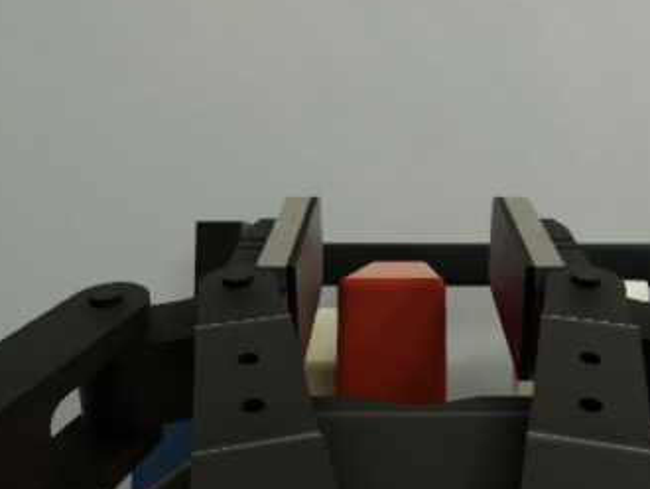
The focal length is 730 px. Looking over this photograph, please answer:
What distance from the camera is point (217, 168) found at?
40.0 cm

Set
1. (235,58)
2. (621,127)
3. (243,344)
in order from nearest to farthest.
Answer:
1. (243,344)
2. (621,127)
3. (235,58)

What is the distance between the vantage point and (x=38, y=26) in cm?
41.5

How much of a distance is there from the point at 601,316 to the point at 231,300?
5.4 cm

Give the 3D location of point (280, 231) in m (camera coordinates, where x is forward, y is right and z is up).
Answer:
(0.137, -0.008, 0.003)

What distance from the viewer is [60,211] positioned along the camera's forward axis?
1.354 ft

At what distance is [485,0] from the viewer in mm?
379

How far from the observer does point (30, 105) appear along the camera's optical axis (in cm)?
41.5

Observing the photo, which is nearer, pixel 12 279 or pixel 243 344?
pixel 243 344

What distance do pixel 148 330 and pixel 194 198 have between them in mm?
294

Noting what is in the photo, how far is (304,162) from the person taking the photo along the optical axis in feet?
1.290

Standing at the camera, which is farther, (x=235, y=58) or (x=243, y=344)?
(x=235, y=58)

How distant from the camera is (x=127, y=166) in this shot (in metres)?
0.407

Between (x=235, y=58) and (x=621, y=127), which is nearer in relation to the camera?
(x=621, y=127)

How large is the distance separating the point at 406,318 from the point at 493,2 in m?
0.277

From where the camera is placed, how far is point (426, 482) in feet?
0.252

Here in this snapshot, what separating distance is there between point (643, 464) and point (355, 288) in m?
0.094

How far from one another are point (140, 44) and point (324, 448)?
1.230 feet

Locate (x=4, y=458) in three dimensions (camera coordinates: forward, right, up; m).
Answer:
(0.092, -0.037, -0.024)

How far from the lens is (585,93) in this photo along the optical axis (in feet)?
1.218

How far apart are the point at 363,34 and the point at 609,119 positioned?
139mm

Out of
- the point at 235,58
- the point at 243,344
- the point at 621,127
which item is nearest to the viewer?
the point at 243,344

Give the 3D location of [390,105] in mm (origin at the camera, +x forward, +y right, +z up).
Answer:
(386, 35, 75)
